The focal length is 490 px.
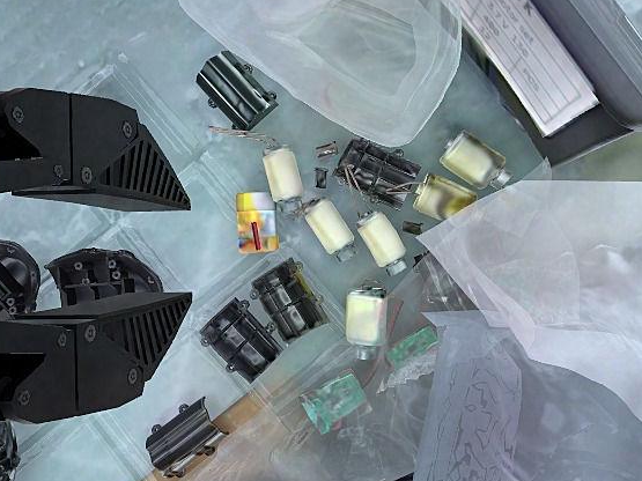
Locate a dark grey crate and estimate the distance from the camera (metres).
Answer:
(595,102), 0.161 metres

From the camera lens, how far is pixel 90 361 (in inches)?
5.41

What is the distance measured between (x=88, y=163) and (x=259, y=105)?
13.1 cm

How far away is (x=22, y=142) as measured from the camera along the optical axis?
0.385 ft

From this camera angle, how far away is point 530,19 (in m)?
0.167

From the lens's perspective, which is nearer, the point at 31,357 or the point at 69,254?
the point at 31,357

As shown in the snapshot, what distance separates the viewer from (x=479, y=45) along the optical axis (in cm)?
21.1

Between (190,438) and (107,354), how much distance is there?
0.429 feet

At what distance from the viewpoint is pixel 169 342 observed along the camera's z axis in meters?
0.184

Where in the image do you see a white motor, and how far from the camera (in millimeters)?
[278,174], 245 millimeters

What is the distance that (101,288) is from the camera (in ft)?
0.889

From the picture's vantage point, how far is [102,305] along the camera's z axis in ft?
0.549

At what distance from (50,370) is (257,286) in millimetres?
139

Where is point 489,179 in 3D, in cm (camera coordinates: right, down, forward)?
(8.4, -3.0, 23.9)

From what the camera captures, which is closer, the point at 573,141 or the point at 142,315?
the point at 142,315

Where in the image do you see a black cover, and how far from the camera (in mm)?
[192,439], 257 mm

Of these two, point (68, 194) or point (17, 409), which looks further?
point (68, 194)

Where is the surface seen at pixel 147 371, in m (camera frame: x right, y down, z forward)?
(-0.057, 0.044, 0.168)

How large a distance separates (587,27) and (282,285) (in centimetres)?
17.7

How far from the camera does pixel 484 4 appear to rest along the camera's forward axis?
0.186 meters
